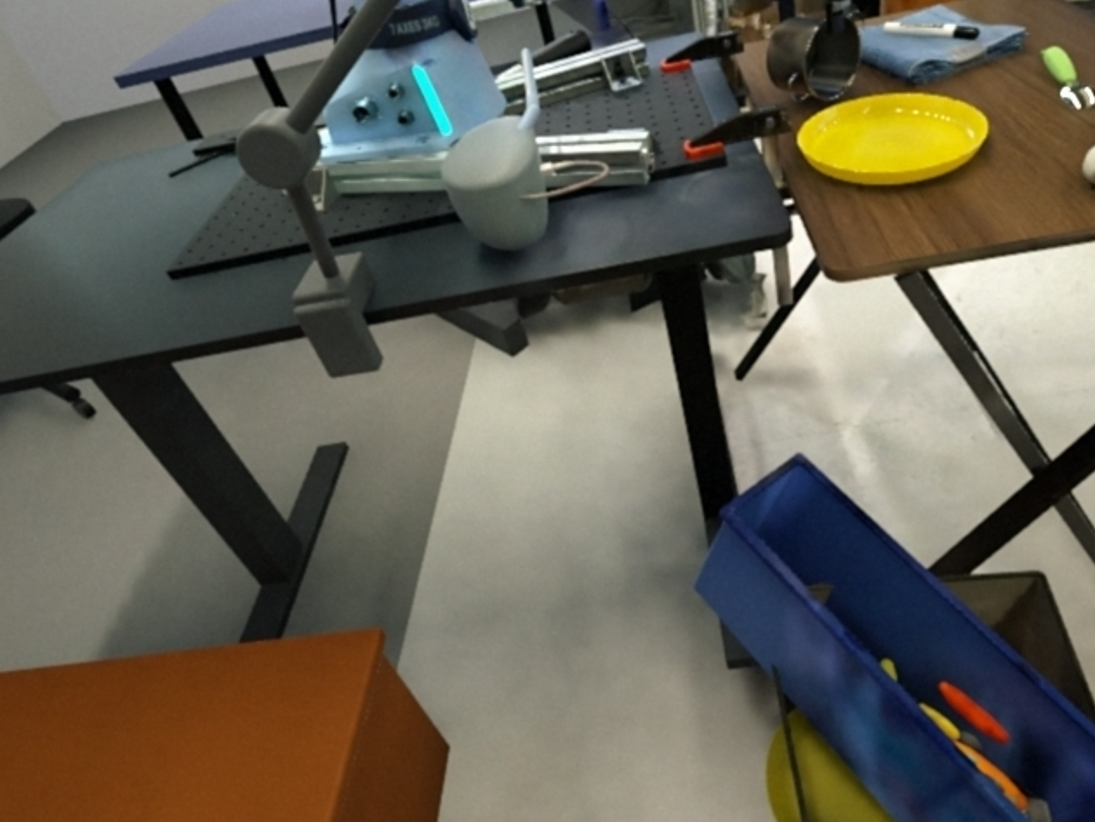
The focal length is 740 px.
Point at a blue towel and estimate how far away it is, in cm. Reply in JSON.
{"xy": [911, 59], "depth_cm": 89.5}
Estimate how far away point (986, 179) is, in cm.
70.0
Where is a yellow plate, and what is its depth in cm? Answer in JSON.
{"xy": [942, 141], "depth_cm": 76.4}
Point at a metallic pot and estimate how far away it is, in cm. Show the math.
Position in the image: (812, 53)
Edges: (766, 62), (861, 54)
Size in pixels = √((861 - 766)² + (62 - 54)²) = 95 px
True size ≈ 11.5 cm
Distance = focal length · true size / size in pixels = 740 · 11.5 / 95 = 89.6 cm
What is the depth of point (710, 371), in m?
1.060
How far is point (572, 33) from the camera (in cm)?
110.3
